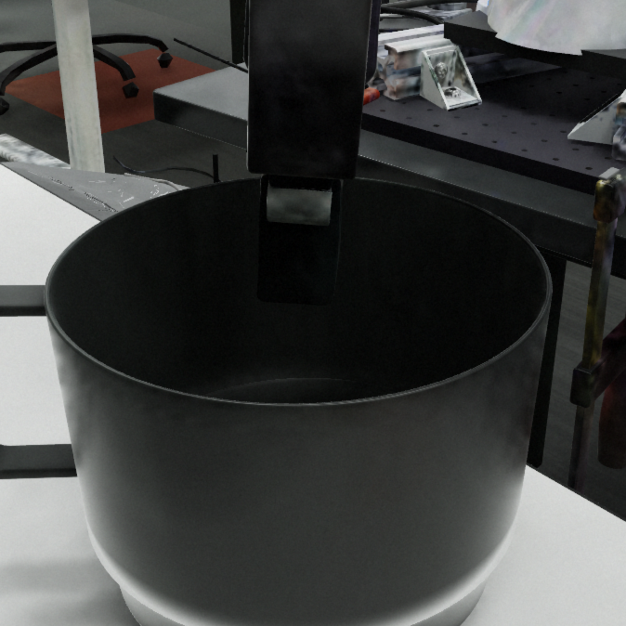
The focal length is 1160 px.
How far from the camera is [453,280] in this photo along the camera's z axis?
340 millimetres

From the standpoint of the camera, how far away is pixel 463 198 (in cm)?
77.4

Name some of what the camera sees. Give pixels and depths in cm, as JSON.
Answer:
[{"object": "black cup", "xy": [207, 458], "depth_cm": 24.7}]

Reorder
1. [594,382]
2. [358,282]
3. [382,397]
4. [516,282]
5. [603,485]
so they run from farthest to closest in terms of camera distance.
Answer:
[603,485] → [594,382] → [358,282] → [516,282] → [382,397]

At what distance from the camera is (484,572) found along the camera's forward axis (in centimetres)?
28.9

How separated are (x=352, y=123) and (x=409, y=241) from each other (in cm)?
8.1

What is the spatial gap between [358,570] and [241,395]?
119 millimetres

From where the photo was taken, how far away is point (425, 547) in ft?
0.875

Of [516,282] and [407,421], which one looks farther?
[516,282]

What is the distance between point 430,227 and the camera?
33.9 centimetres

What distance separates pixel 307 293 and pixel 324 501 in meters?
0.085

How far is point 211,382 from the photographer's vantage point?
0.367 meters

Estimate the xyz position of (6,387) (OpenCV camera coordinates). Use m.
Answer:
(-0.108, 0.026, 0.412)

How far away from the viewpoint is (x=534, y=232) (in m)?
0.744

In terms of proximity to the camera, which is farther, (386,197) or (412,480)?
(386,197)

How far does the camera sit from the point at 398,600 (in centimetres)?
27.2

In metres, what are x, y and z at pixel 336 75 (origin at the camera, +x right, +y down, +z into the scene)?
(0.005, -0.054, 0.262)

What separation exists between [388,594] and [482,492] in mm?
32
